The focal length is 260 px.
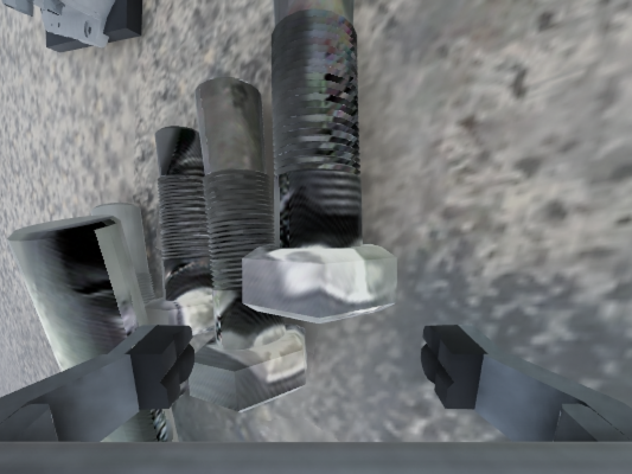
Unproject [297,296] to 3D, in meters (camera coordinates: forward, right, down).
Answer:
(0.109, -0.008, 0.025)

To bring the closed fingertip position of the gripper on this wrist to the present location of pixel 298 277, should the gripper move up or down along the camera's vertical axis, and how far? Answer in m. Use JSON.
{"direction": "up", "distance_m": 0.019}

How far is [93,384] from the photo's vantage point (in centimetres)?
6.1

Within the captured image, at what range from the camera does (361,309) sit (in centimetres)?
11.4

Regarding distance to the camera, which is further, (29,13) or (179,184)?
(29,13)

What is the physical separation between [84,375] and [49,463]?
3.2 centimetres

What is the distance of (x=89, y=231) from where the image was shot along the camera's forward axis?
0.133 metres

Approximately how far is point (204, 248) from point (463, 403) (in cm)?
19.4

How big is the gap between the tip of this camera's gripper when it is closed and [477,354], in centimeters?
5.0

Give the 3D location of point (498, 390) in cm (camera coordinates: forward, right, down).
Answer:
(6.8, 4.6, 3.9)

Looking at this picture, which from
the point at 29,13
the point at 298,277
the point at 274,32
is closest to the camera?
the point at 298,277

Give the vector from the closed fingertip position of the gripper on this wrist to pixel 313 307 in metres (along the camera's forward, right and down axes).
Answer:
(0.015, 0.002, -0.007)

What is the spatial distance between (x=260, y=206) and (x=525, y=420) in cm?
14.8

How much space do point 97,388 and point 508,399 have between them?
0.101 m

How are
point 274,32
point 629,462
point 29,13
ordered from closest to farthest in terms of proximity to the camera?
point 629,462 → point 274,32 → point 29,13

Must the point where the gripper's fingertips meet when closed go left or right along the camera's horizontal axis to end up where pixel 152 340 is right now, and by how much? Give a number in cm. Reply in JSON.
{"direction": "left", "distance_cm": 4.4}

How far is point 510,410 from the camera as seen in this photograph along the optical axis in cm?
6.6

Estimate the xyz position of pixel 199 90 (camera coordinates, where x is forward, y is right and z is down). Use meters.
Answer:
(0.166, -0.076, -0.095)

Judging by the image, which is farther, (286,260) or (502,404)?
(286,260)

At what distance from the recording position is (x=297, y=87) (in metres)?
0.125

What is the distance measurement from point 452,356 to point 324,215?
0.074 metres

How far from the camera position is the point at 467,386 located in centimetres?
7.3

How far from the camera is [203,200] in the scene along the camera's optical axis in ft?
0.698

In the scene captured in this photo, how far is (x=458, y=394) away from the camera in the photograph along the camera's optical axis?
0.241 feet

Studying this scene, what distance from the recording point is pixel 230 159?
0.161 m

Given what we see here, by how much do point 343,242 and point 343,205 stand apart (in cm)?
1.7

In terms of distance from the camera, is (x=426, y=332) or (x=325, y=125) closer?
(x=426, y=332)
